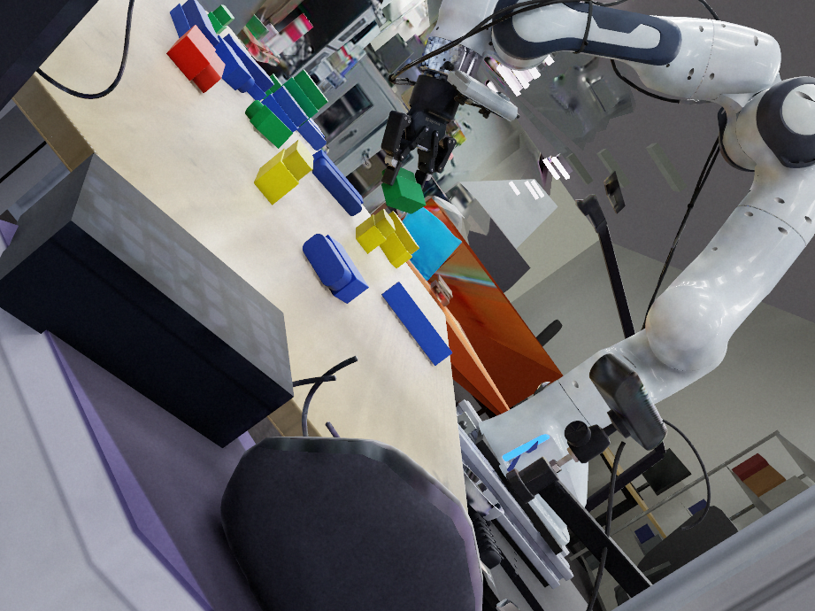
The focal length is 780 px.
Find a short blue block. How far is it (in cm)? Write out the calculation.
Position in the image: (349, 276)
Endpoints: (313, 235), (354, 298)
Size in the image = sqrt((354 - 313)**2 + (298 - 235)**2) = 75 px
Real size ~ 8.3 cm
Depth = focal length * real size / size in the image = 780 * 8.3 / 75 = 86.3 cm
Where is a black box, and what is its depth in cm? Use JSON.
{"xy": [79, 243], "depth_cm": 29.3}
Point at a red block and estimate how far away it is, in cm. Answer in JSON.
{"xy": [186, 51], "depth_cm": 87.5}
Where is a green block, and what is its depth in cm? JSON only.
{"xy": [406, 188], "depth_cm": 120.0}
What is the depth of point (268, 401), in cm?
36.8
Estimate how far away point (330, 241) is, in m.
0.838
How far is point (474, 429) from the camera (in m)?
1.317
